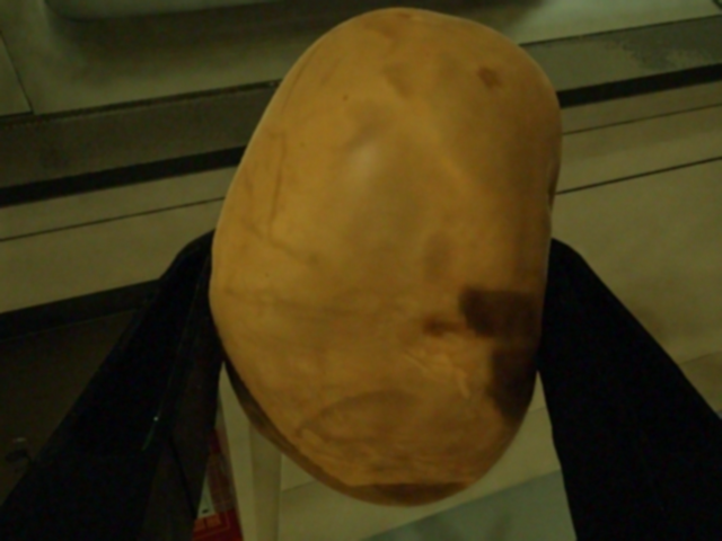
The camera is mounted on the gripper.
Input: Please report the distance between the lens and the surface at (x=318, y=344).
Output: 8.5 cm.
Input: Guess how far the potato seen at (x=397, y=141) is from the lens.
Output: 7.6 cm.
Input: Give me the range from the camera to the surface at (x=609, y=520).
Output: 8.1 cm.
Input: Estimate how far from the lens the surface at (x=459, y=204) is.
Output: 7.8 cm.
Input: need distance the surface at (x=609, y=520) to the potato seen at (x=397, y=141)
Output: 5.4 cm.
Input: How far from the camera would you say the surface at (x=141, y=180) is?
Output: 25.7 cm.
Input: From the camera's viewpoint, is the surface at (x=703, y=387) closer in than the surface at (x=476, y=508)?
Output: Yes.
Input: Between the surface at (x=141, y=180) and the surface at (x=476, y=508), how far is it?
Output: 111.8 cm.
